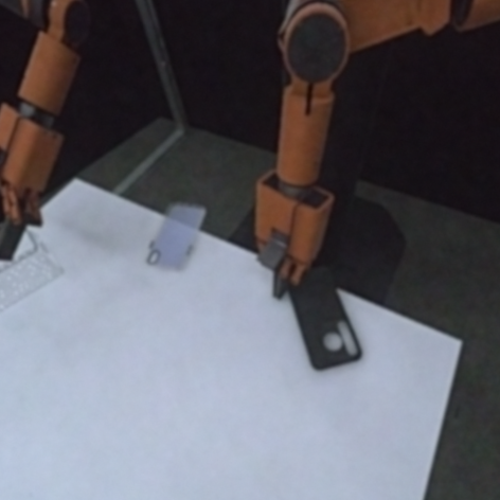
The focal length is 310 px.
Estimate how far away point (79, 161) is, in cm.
167.6
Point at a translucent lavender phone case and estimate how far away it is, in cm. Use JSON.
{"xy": [183, 218], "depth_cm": 61.2}
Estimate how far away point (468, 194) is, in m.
1.372
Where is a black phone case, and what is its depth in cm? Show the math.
Location: (321, 302)
Endpoints: (298, 326), (346, 310)
Size in the image = √((346 - 298)² + (326 - 310)²) = 51 px
True size ≈ 7.9 cm
Depth = focal length · true size / size in the image = 310 · 7.9 / 51 = 48.0 cm
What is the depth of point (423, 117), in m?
1.208
